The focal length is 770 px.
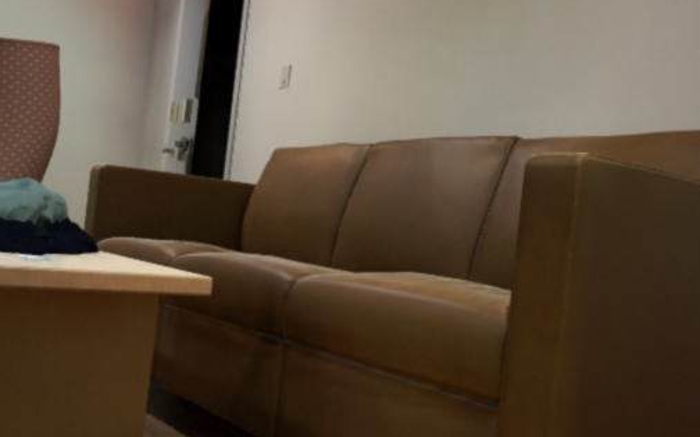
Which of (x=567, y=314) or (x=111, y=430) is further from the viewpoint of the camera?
(x=111, y=430)

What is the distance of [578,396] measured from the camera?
1077mm

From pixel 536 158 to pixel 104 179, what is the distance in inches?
70.08

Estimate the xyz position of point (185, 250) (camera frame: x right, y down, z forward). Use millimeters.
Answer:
(-453, 88, 2116)

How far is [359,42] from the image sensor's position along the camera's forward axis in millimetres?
2793

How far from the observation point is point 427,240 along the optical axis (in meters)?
2.046

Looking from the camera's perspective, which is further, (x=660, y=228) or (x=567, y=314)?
(x=660, y=228)

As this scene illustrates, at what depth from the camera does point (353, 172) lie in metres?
2.450

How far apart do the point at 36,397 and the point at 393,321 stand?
1.902 ft

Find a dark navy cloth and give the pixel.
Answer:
(2, 232)

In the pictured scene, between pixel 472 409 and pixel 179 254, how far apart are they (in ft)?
3.720

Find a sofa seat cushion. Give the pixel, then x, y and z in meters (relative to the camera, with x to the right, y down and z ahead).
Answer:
[367,330], at (0.031, 0.199, 1.364)

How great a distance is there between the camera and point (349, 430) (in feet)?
4.570

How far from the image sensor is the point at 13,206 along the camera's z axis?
4.351ft

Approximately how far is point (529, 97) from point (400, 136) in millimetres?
539

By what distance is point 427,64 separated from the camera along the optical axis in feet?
8.172

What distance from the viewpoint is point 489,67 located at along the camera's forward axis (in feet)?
7.455

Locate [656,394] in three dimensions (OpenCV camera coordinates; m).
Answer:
(0.477, 0.275, 1.197)

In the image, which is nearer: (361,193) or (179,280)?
(179,280)
